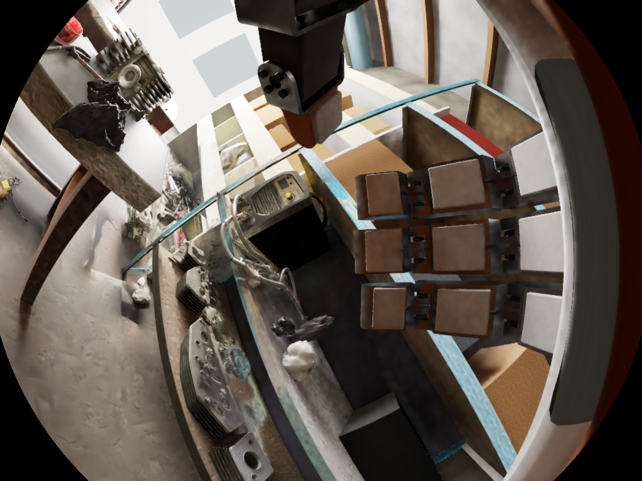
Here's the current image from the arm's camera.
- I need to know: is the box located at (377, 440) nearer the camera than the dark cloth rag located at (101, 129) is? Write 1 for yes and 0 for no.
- 0
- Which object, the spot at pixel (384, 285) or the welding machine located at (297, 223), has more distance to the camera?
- the welding machine located at (297, 223)
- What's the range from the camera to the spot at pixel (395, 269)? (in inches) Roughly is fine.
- 5 inches
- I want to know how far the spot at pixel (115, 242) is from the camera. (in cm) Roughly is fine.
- 74 centimeters
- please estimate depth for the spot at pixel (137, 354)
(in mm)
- 582 millimeters
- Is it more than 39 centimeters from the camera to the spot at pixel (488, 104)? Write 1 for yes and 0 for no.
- 1
